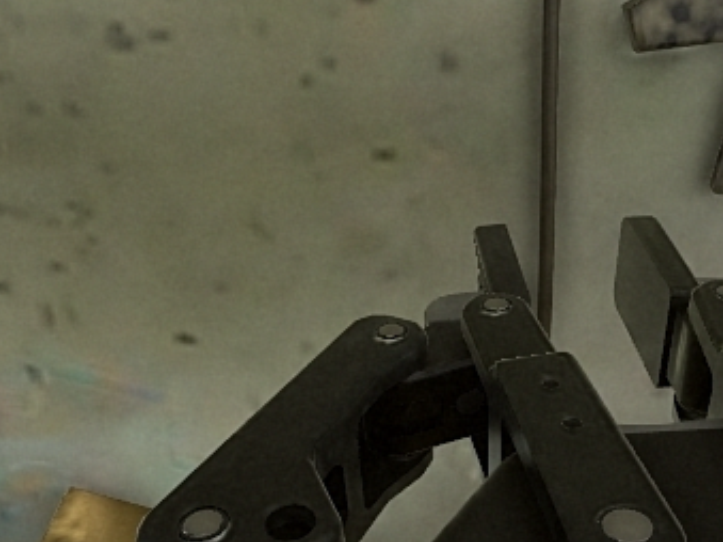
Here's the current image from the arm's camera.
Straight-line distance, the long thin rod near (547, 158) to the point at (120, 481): 18.5 centimetres.
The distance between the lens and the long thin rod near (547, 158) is 21.5 centimetres.
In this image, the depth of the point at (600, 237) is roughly 23.0 centimetres.
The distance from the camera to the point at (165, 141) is 22.3 centimetres.
